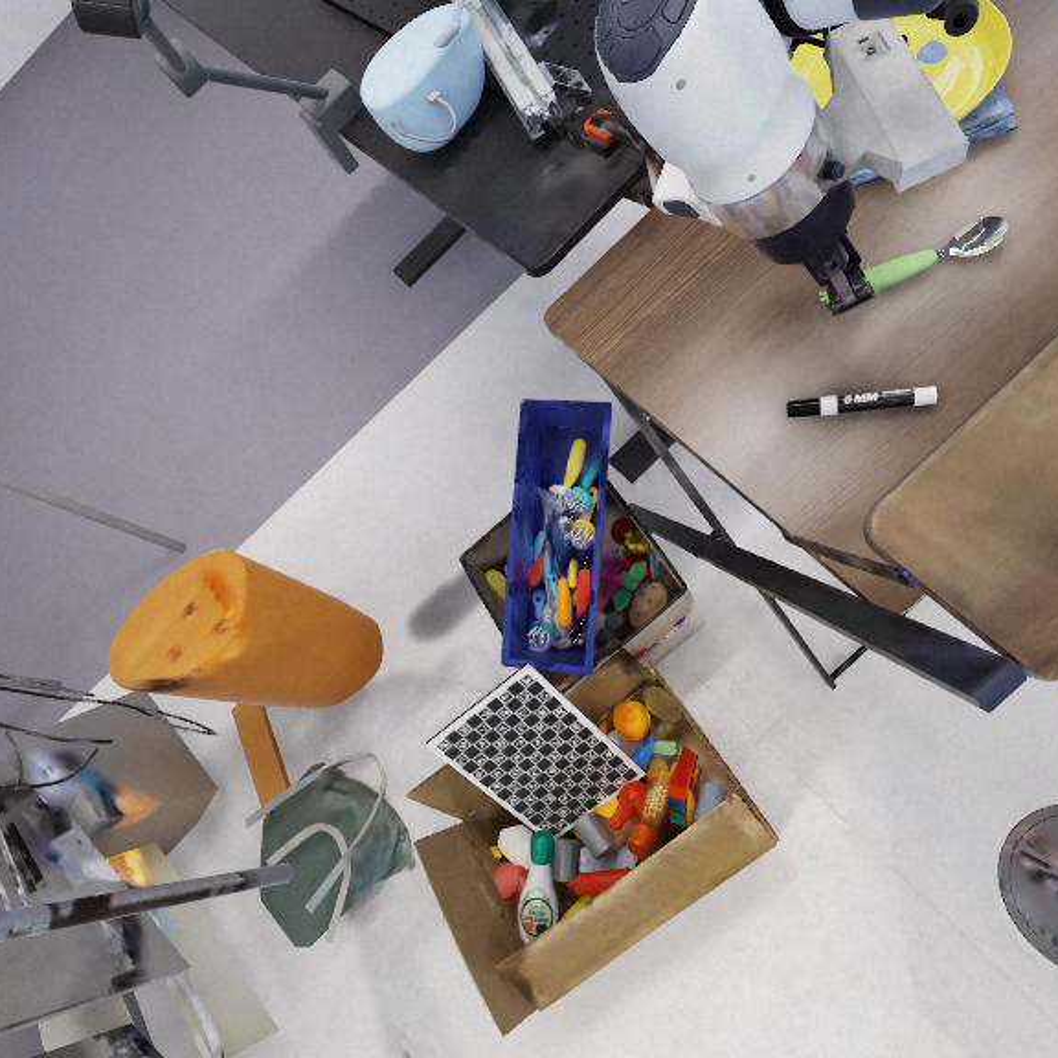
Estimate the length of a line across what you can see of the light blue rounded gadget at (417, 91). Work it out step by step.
Actual size ≈ 14.2 cm
Edge pixels: (382, 127), (477, 32)
Apparent size = sqrt((477 - 382)^2 + (127 - 32)^2) = 134 px
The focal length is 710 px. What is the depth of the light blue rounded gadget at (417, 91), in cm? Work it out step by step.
Depth = focal length * actual size / apparent size = 710 * 14.2 / 134 = 75.2 cm
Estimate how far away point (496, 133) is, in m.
0.81
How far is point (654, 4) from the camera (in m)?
0.37
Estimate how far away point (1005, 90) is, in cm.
65.1
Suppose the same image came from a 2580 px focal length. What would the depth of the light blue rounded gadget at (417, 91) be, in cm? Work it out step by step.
Depth = focal length * actual size / apparent size = 2580 * 14.2 / 134 = 273.4 cm
